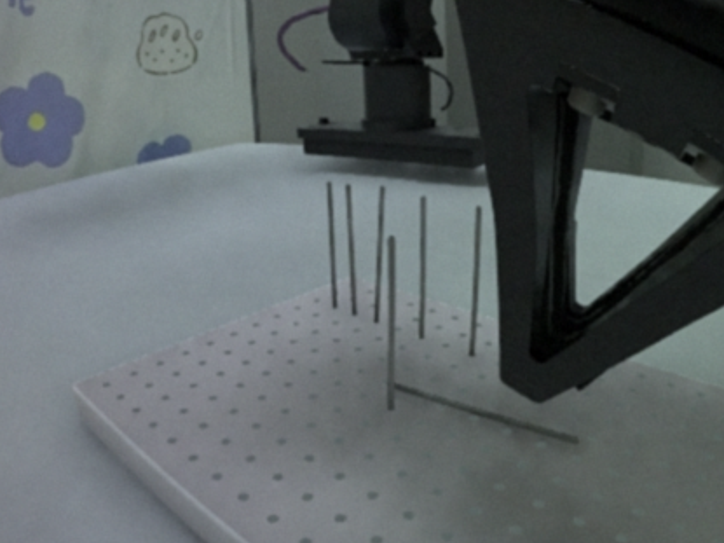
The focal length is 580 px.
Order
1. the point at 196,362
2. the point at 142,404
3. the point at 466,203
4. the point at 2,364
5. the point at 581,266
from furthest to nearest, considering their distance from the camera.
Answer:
the point at 466,203
the point at 581,266
the point at 2,364
the point at 196,362
the point at 142,404

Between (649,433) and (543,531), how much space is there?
4.8cm

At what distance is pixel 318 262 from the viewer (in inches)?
11.90

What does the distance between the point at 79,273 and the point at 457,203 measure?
0.864ft

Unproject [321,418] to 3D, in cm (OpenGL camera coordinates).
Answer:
(-1.0, -3.8, -14.7)

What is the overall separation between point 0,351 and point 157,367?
9.2 centimetres

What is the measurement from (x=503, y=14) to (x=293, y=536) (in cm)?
10.0

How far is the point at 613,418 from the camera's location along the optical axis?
141mm

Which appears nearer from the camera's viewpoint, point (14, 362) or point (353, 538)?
point (353, 538)

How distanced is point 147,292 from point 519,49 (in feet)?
0.760

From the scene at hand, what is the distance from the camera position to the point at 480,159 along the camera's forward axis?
47.5cm

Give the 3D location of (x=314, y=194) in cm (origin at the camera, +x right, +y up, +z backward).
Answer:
(-3.7, 6.1, -45.9)

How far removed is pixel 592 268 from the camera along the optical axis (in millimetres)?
285

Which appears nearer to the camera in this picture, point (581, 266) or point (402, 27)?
point (581, 266)

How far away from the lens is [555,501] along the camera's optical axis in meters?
0.114

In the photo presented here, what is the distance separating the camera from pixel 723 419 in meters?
0.136

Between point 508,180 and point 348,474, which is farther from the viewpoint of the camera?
point 348,474

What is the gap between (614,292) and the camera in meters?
0.116

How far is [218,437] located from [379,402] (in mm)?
44

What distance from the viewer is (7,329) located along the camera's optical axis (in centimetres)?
22.7

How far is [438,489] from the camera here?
12.1cm

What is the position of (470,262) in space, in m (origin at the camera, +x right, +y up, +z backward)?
(0.056, 0.005, -0.297)

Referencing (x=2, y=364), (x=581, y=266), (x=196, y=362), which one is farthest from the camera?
(x=581, y=266)
